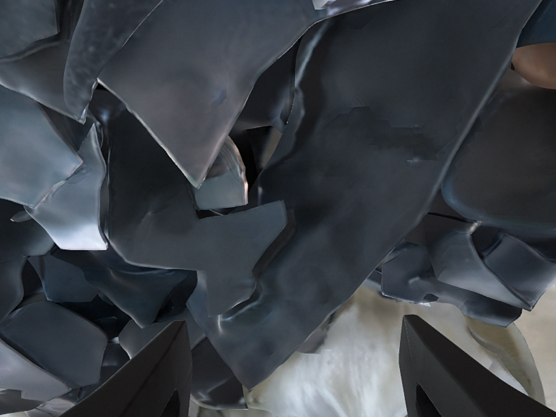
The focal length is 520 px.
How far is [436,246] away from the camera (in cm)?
20.6

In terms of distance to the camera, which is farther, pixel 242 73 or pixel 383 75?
pixel 383 75

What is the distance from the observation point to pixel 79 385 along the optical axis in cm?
35.8

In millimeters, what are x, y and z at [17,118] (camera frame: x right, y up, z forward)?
(-85, 29, 168)

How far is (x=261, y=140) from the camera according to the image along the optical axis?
0.619 ft

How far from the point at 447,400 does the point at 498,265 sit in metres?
0.132

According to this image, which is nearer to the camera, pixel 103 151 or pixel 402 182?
pixel 402 182

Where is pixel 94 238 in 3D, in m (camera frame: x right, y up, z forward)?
(-0.074, -0.012, 0.208)

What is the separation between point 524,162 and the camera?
0.568ft

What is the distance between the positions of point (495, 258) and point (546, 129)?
5.2cm

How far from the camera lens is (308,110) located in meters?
0.172

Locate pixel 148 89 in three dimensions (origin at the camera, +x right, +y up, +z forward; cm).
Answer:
(-3.6, 3.3, 14.5)

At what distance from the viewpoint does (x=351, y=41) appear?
0.473ft

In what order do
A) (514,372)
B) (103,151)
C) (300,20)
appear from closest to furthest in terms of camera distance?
(300,20), (103,151), (514,372)

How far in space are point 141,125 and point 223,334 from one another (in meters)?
0.089

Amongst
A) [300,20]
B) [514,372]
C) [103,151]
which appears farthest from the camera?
[514,372]

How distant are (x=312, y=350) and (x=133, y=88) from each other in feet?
0.631

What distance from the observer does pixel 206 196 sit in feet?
0.614

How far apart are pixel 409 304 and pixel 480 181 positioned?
4.91 inches

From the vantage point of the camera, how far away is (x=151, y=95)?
0.478 ft

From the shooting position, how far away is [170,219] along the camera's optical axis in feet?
0.622

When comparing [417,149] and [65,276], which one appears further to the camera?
[65,276]

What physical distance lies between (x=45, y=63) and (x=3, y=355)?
23.3cm
